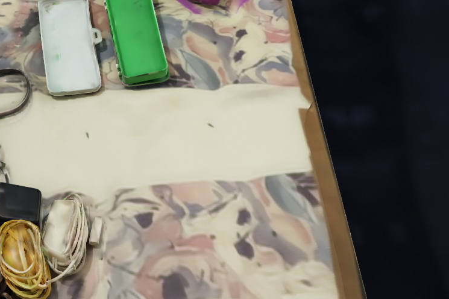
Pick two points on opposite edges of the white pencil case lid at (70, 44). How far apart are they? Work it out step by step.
Real span ≈ 9.2 cm
Endpoints: (42, 47), (101, 41)
Apparent span = √((101 - 42)² + (47 - 41)²) = 59 px
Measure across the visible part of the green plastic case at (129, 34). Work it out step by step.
Real span ≈ 7.4 cm
Endpoints: (111, 38), (158, 28)
Apparent span = √((158 - 111)² + (38 - 28)²) = 48 px
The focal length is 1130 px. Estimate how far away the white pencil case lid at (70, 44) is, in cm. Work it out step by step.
Distance from the camera = focal length × real span / apparent span = 1130 × 9.2 / 59 = 176.2 cm
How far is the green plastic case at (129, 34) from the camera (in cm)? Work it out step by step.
Distance from the camera = focal length × real span / apparent span = 1130 × 7.4 / 48 = 174.2 cm
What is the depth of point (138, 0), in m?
1.768
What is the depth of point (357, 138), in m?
2.237
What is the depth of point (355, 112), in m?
2.283
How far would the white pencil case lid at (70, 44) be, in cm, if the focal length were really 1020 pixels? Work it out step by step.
Distance from the camera = focal length × real span / apparent span = 1020 × 9.2 / 59 = 159.1 cm
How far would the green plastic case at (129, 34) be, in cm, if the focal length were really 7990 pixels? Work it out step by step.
Distance from the camera = focal length × real span / apparent span = 7990 × 7.4 / 48 = 1231.8 cm
